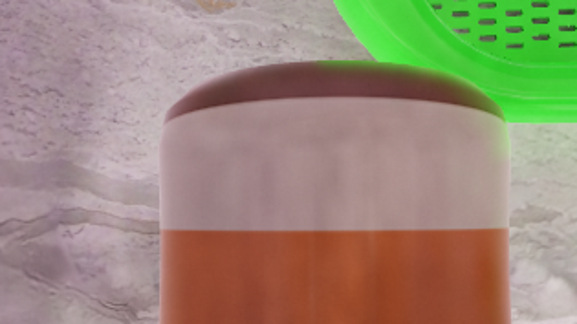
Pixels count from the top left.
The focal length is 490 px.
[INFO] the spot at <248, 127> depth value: 5.6 cm
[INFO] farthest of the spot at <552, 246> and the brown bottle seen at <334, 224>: the spot at <552, 246>
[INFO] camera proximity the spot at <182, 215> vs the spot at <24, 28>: the spot at <182, 215>
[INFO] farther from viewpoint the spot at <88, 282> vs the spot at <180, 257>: the spot at <88, 282>
